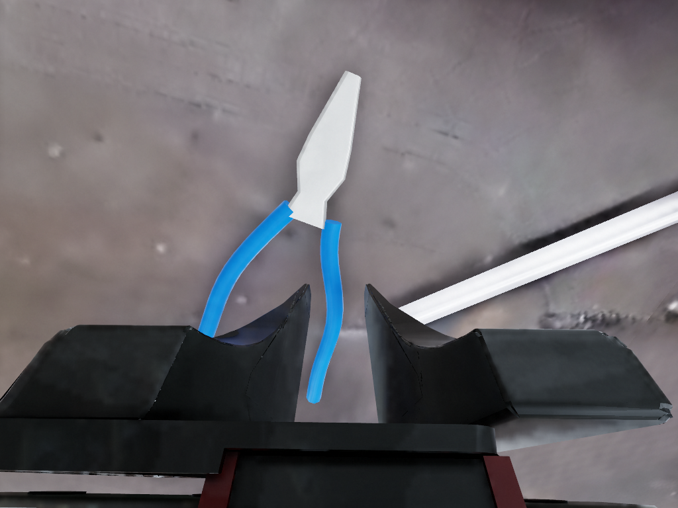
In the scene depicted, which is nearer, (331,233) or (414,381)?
(414,381)

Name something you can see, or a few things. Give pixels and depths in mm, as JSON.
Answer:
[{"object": "blue handled pliers", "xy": [312, 161], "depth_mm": 128}, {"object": "t-handle wrench", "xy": [519, 268], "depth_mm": 143}]

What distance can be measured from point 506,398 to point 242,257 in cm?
13.6

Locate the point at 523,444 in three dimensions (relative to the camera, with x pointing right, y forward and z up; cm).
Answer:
(3.5, 4.9, -3.6)

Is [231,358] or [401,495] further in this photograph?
[231,358]

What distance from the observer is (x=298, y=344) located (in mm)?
116

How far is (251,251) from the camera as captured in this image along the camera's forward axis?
143 mm

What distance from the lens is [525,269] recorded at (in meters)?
0.142

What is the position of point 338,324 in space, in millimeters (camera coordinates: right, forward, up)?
(0, 159, -43)

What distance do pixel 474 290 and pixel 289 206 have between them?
0.112 metres

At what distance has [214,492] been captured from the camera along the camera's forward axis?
25mm

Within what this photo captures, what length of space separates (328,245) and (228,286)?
0.064 m

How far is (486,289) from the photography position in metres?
0.145

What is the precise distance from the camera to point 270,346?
2.94 inches

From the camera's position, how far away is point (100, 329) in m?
0.036

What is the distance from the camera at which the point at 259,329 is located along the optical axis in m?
0.082

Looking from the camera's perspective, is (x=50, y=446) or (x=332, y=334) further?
(x=332, y=334)

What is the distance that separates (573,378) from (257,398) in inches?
2.48
